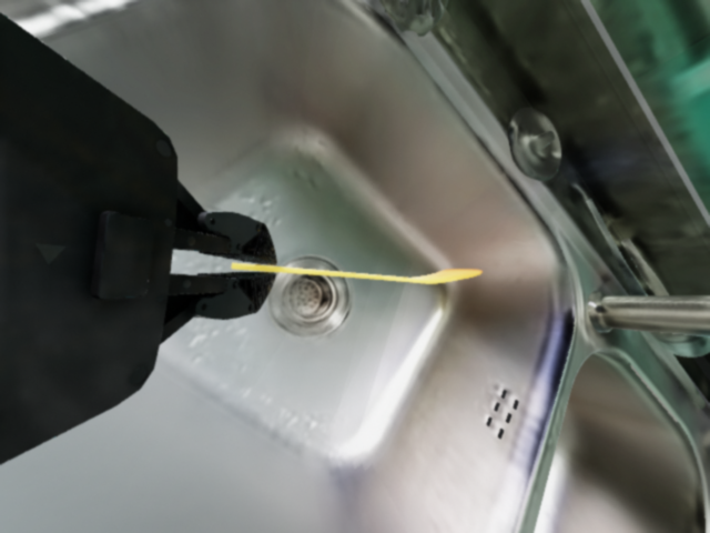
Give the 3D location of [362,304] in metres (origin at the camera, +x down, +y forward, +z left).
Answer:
(0.056, 0.309, -0.010)

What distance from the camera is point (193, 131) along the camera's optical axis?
17.8 centimetres

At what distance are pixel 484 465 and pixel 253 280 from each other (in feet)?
0.827

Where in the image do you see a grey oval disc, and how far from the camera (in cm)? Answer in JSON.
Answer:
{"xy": [537, 134], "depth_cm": 22.1}

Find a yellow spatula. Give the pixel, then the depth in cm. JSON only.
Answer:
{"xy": [458, 275], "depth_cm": 26.9}

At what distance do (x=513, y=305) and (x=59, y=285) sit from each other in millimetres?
344

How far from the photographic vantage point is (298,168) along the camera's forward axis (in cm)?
29.6

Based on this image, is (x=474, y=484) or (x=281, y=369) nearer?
(x=474, y=484)

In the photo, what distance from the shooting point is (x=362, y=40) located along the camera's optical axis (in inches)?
7.27

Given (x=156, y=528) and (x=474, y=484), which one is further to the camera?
(x=474, y=484)

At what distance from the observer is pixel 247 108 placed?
207 mm

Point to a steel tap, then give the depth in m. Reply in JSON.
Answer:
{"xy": [687, 314], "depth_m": 0.176}

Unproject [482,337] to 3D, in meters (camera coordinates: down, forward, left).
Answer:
(0.091, 0.276, -0.165)

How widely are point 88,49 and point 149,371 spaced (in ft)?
0.517

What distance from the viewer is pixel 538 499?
0.165 metres

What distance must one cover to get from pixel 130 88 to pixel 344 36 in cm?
16.6

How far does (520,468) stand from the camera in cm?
17.2

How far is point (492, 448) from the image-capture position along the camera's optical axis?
193 mm

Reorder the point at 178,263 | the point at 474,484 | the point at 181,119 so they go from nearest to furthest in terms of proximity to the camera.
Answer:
1. the point at 181,119
2. the point at 474,484
3. the point at 178,263

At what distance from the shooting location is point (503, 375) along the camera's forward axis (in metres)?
0.227
